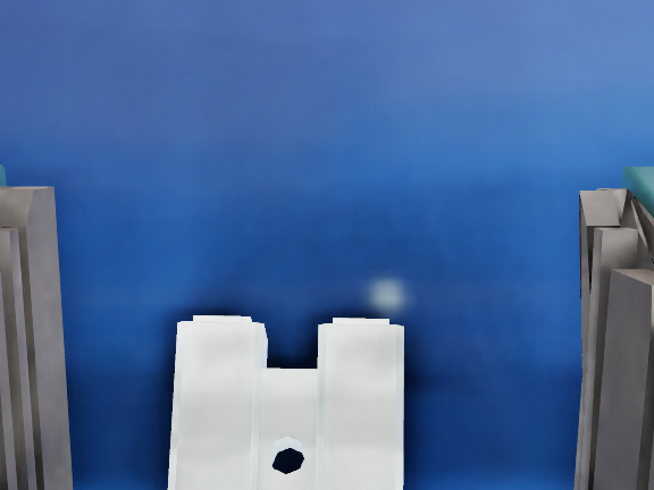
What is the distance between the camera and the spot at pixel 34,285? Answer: 7.4 centimetres
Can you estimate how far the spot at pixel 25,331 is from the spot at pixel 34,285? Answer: 0.3 centimetres
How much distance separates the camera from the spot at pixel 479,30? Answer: 11.2 centimetres
